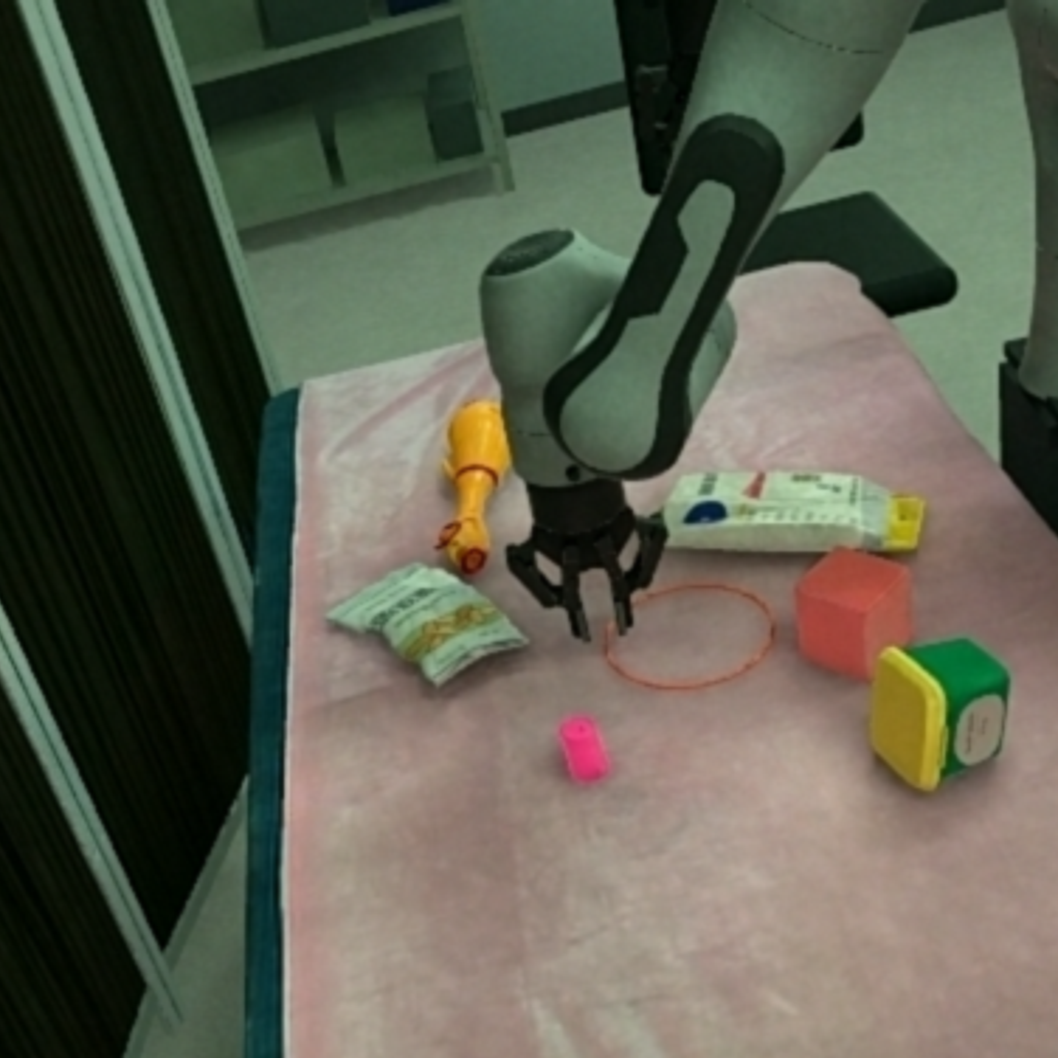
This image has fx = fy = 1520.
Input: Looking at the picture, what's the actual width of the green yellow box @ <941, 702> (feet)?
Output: 0.3 ft.
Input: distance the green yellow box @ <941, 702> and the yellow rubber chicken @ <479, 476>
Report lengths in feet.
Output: 2.0 ft.
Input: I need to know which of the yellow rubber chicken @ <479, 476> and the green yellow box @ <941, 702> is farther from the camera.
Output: The yellow rubber chicken.
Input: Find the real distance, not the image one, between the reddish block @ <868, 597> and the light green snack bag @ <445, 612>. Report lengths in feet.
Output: 1.2 ft.
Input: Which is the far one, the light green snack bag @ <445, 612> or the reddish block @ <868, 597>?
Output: The light green snack bag.
